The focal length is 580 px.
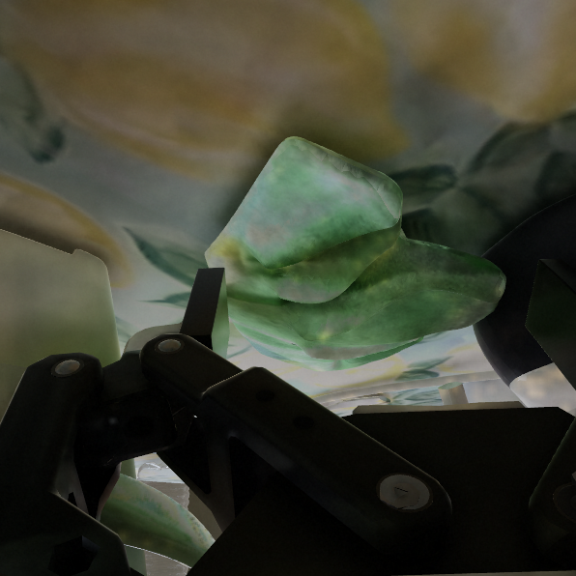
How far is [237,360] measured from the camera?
12.51 inches

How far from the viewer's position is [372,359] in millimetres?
288

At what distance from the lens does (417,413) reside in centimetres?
10.0

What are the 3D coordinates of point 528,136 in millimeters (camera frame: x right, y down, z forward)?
(62, -39, 149)

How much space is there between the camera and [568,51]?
0.405 feet

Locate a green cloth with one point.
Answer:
(345,307)

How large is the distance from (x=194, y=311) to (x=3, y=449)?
0.053m

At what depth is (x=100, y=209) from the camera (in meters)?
0.172

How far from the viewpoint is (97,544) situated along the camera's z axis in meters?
0.073

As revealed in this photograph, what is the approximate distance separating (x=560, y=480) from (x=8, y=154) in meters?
0.141

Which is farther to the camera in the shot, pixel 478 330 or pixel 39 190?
pixel 478 330

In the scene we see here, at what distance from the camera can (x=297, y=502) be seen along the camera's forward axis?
3.21 inches

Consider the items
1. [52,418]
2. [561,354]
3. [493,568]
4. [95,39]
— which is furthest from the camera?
[561,354]

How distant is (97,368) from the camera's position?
109mm

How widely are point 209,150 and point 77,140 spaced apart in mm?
32

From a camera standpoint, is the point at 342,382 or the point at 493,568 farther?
the point at 342,382

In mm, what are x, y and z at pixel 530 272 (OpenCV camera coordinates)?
(75, -5, 177)

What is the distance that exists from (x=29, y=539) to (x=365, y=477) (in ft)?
0.144
